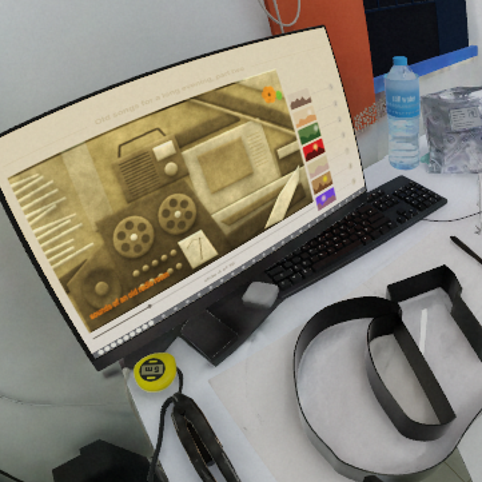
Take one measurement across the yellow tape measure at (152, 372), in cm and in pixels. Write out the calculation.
Physical size ≈ 7.3 cm
Edges: (133, 372), (182, 372)
Size in the image = 182 - 133 = 49 px
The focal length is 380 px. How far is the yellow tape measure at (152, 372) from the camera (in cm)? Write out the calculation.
Distance from the camera = focal length · physical size / size in the image = 380 · 7.3 / 49 = 56.6 cm
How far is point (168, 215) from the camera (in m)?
0.46
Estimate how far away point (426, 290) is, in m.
0.53
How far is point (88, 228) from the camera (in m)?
0.42
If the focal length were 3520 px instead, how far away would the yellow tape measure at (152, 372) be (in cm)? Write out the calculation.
Distance from the camera = focal length · physical size / size in the image = 3520 · 7.3 / 49 = 524.4 cm
